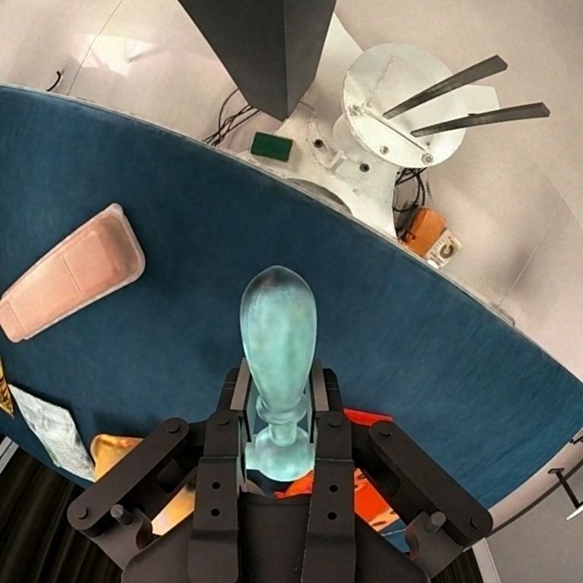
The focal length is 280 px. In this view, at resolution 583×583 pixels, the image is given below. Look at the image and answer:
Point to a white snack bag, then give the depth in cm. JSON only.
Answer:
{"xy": [36, 410], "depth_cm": 22.8}

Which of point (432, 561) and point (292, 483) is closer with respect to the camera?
point (432, 561)

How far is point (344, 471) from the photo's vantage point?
0.234ft

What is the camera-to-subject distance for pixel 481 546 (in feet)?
1.86

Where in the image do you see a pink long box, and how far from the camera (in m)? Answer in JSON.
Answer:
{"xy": [84, 263], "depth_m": 0.147}

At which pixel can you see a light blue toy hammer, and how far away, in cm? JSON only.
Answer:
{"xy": [278, 347], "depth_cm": 10.1}

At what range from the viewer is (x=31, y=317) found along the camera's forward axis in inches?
6.46

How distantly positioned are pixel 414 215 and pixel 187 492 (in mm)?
879

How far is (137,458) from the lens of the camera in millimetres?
75

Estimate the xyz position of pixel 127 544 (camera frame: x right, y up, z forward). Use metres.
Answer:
(-0.049, -0.076, 0.051)

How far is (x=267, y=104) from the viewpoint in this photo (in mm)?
597

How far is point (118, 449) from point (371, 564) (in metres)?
0.26

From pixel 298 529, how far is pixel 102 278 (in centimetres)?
16.9

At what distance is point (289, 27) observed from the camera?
20.0 centimetres

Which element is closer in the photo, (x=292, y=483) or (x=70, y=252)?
(x=70, y=252)

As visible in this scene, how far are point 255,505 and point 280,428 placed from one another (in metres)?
0.06

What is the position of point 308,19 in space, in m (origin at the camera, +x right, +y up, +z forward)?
(0.020, 0.318, 0.223)

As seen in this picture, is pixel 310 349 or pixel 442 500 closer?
pixel 442 500

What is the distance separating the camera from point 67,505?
0.36 m

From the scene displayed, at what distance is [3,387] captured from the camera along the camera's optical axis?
8.75 inches
